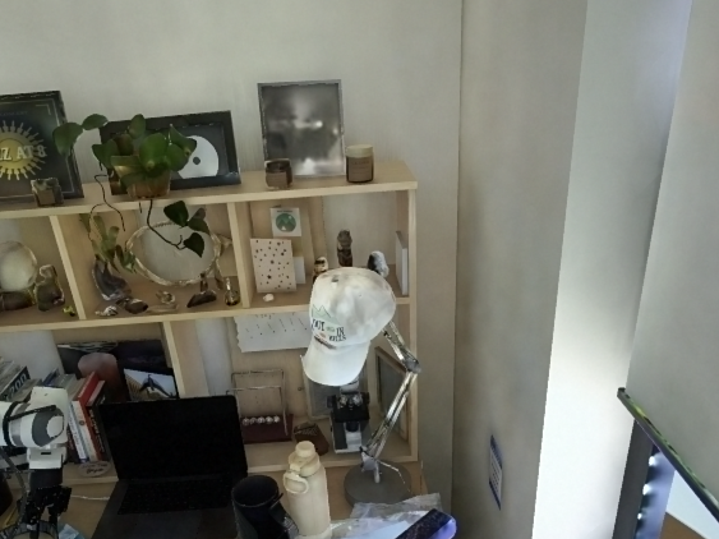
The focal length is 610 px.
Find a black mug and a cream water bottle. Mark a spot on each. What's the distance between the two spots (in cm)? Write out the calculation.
Black mug: at (248, 502), depth ≈ 140.0 cm
Cream water bottle: at (309, 510), depth ≈ 133.9 cm
Offset in the image plane ≈ 14.3 cm
Depth offset = 140.0 − 133.9 = 6.1 cm
Distance = √(offset in the image plane² + depth offset²) = √(14.3² + 6.1²) = 15.5 cm
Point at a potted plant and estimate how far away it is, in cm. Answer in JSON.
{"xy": [148, 165], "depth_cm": 129.7}
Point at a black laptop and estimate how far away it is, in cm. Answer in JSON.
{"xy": [196, 471], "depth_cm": 165.4}
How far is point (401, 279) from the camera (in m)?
1.453
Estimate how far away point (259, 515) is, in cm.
130.1
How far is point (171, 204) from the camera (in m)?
1.308
